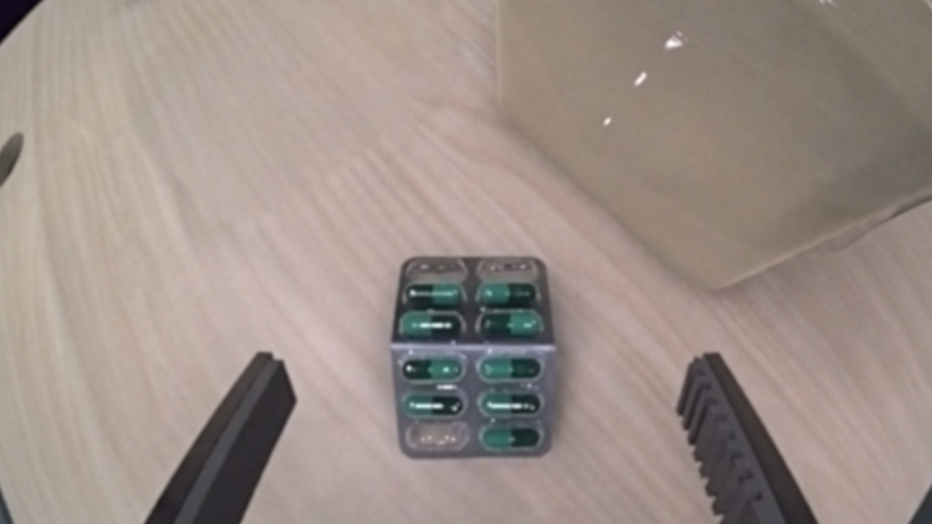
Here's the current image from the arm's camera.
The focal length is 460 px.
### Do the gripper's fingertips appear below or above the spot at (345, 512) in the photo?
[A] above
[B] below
[A] above

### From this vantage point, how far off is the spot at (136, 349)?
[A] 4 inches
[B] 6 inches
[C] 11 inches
[B] 6 inches

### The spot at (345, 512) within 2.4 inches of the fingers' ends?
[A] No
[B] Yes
[A] No

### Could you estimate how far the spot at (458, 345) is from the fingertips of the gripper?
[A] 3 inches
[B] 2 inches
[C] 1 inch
[A] 3 inches

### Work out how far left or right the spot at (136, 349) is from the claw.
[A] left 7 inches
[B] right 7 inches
[A] left 7 inches

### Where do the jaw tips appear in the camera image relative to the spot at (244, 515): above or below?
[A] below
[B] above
[B] above

